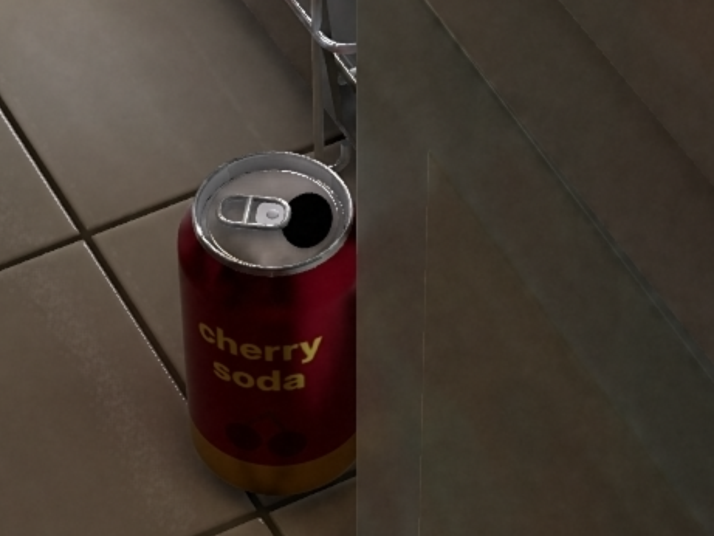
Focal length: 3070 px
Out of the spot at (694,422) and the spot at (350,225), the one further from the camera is the spot at (350,225).
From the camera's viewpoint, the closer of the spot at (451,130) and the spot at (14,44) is the spot at (451,130).
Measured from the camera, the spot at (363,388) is 99.3 cm away.
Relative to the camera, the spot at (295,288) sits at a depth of 102.3 cm.
